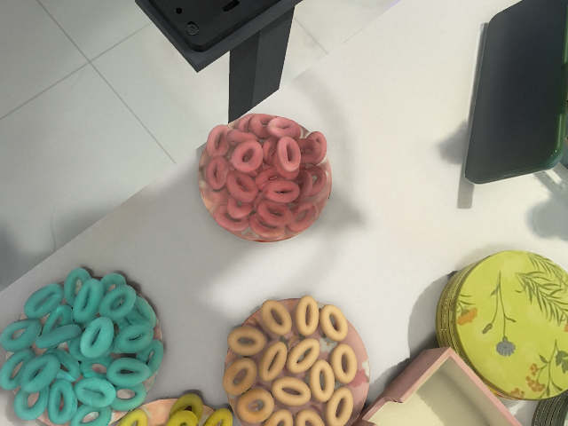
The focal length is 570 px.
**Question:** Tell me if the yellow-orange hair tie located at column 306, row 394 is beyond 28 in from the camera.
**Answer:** No

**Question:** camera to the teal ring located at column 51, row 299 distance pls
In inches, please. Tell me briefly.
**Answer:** 15.0 in, roughly.

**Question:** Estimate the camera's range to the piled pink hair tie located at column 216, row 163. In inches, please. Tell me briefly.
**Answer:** Looks like 16.5 in.

